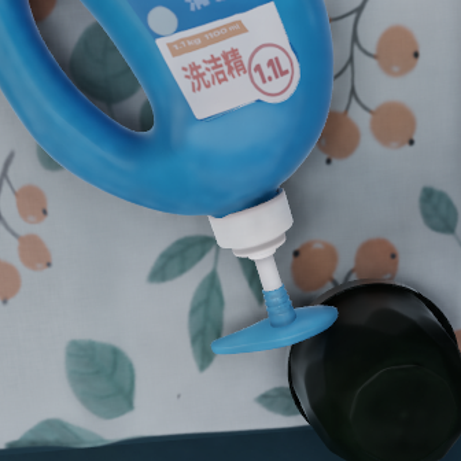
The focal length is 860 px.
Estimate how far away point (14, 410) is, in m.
0.422
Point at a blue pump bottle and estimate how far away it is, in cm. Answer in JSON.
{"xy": [247, 135], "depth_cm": 33.7}
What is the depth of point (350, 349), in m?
0.365
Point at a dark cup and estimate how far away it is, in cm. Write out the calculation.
Pixel: (401, 380)
Endpoints: (307, 418), (455, 344)
Size in pixels = √((455 - 307)² + (418 - 344)²) = 165 px
True size ≈ 7.2 cm
Depth = focal length × true size / size in pixels = 860 × 7.2 / 165 = 37.5 cm
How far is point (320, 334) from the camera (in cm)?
39.1
